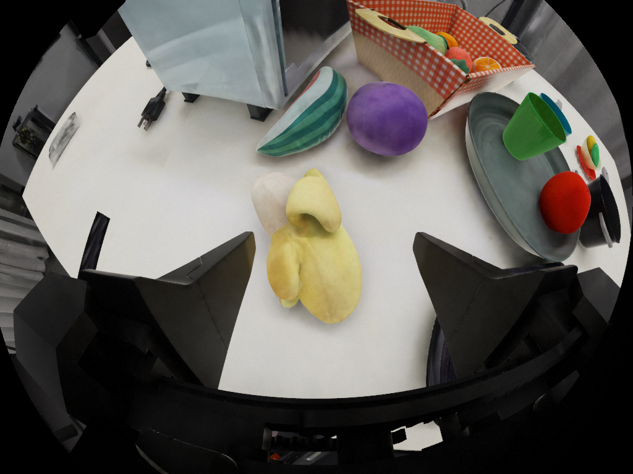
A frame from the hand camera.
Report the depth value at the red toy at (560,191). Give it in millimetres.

157 millimetres

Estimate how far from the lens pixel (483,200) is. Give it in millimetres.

209 millimetres

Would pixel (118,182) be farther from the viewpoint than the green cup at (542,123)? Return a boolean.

true

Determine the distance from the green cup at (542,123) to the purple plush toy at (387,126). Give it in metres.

0.202 metres

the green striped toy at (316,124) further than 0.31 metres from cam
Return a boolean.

false

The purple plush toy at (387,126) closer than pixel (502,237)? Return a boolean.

true

